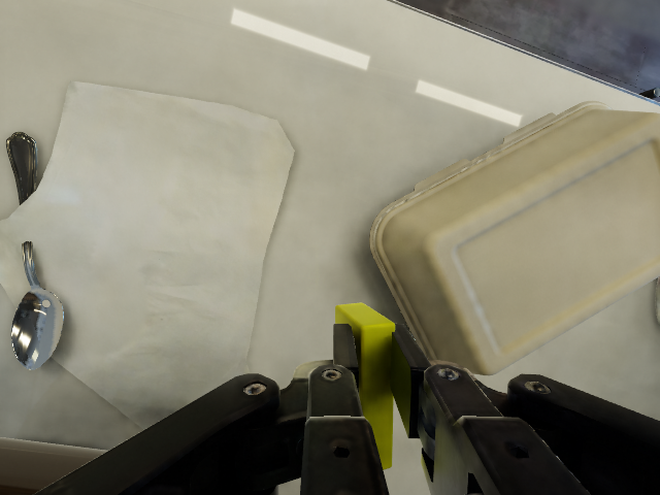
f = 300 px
From this vantage point, how far off is the silver spoon located at (35, 342)? Spell it out. -> two hundred twenty-five millimetres
What depth would a depth sensor at the camera report for the white paper towel sheet located at (198, 198)? Spell it out. -> two hundred thirty-nine millimetres
Depth reading at point (375, 130)? Spell it out. -> two hundred fifty-five millimetres
From where this photo was taken, how far away is point (130, 121)? Spell it out. -> two hundred twenty-six millimetres
